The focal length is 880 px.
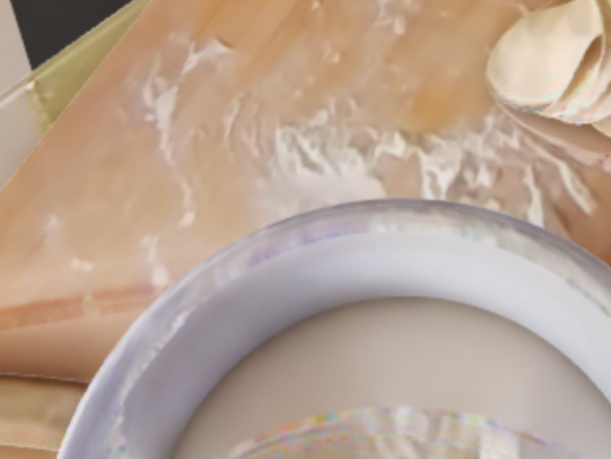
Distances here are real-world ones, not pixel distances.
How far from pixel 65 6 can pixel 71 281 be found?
509mm

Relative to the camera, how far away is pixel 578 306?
0.301 meters

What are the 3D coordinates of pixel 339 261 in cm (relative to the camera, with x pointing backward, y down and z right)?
(-33.3, 1.2, 1.3)

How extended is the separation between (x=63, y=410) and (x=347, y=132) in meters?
0.188

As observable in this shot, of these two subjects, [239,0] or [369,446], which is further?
[239,0]

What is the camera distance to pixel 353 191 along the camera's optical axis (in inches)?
16.99

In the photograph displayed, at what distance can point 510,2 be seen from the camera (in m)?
0.438

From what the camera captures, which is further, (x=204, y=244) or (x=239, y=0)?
(x=239, y=0)

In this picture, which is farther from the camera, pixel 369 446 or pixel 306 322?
pixel 306 322

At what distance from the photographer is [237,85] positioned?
474 millimetres

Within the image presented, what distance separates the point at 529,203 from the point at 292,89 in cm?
14.0

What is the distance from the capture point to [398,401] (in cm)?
34.3

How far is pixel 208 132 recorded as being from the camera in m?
0.470

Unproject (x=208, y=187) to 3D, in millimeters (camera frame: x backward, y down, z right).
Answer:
(-459, -22, -49)

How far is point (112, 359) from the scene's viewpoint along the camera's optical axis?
330 millimetres

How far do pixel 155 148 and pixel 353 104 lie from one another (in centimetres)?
10.9

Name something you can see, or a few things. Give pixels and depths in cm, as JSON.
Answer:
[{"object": "dough wrapper", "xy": [539, 51], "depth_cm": 40.7}]

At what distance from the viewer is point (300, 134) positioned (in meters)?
0.452
